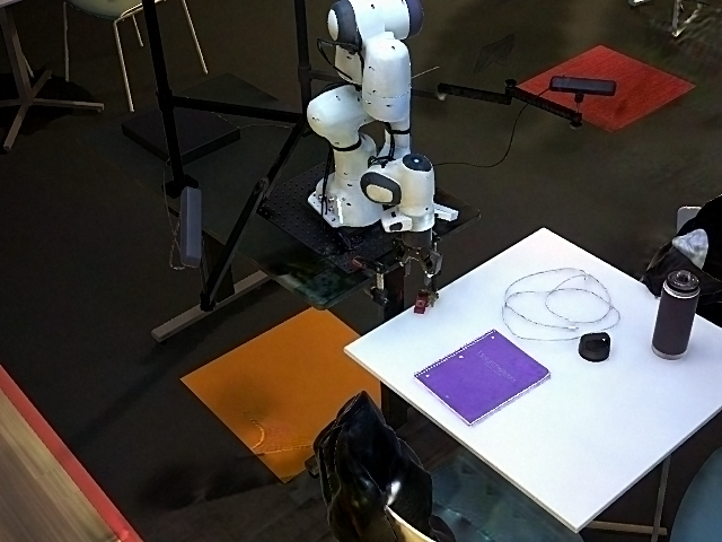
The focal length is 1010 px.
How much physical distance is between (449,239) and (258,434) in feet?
4.065

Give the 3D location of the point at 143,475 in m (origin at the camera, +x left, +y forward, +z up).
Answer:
(0.686, 3.205, -0.647)

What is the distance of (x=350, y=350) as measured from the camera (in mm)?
2564

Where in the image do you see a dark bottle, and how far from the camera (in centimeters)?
[667,334], 245.3 centimeters

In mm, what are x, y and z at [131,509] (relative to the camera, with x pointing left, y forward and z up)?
(702, 3103, -730)

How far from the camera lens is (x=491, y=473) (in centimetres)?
255.8

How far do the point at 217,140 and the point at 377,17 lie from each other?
3.377ft

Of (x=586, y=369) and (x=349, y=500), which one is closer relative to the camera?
(x=349, y=500)

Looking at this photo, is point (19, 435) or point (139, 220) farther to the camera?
point (139, 220)

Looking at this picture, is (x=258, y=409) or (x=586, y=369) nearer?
(x=586, y=369)

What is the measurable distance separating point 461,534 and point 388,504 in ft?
1.371

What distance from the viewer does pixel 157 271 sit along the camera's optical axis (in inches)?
157.71

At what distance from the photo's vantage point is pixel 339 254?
8.853 feet

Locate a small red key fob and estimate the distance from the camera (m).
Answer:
(422,302), 2.688 m

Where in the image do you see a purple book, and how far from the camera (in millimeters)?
[499, 364], 2494 millimeters

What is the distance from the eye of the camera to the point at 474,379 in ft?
8.057

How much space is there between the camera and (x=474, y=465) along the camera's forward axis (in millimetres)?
2579

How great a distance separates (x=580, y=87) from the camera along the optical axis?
2645 mm

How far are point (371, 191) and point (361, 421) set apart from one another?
2.008 feet

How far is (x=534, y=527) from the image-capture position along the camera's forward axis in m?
2.428
